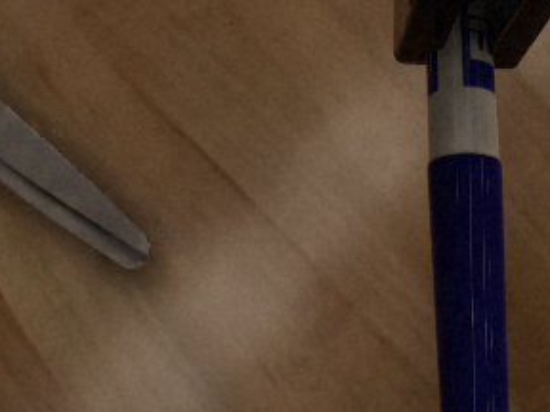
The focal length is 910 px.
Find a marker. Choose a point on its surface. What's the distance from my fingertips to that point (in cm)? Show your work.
Where the fingertips would meet: pixel (451, 21), depth ≈ 16.8 cm
Marker: pixel (455, 107), depth ≈ 15.1 cm
Forward = object depth - fingertip depth = 15.1 - 16.8 = -1.7 cm
Right of the fingertips ≈ -0.4 cm
Down from the fingertips ≈ 1.6 cm
Straight-line distance = √(forward² + right² + down²) = √((-1.7)² + (-0.4)² + 1.6²) = 2.4 cm
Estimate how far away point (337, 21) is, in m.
0.23
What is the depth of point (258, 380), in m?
0.20
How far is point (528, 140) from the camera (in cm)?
21.7
